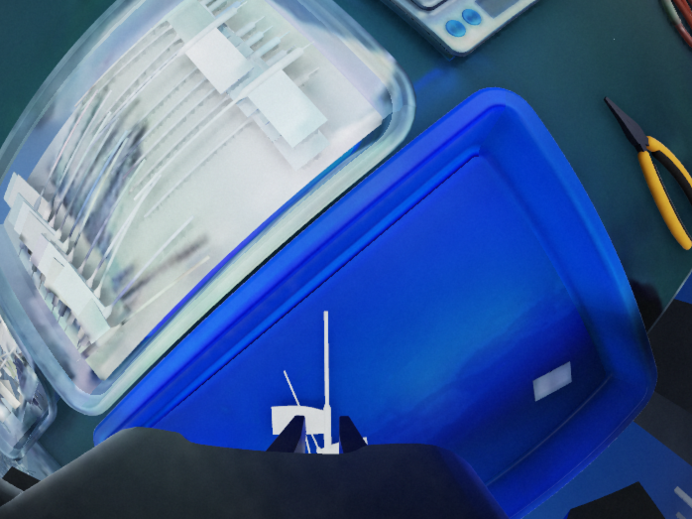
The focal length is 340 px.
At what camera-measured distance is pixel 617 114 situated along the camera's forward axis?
0.156 meters

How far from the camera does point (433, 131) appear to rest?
0.130 metres

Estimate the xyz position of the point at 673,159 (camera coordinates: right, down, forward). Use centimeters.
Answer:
(23.1, -7.2, 15.6)

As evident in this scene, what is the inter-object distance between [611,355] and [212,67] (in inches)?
10.39

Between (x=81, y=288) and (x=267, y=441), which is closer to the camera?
(x=81, y=288)

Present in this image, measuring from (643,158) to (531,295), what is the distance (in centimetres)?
12.6

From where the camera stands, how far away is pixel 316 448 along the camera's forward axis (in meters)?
0.177

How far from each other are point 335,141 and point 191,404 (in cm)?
16.2

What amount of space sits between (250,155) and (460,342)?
0.137m

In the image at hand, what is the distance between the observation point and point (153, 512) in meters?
0.017

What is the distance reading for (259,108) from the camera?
0.104 m

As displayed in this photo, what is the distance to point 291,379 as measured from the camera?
0.563 feet

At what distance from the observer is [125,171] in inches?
4.44

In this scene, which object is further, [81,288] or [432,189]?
[432,189]

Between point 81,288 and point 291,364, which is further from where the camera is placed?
point 291,364

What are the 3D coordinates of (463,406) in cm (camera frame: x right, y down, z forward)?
(6.8, 8.4, 17.6)

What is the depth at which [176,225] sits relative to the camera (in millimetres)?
116
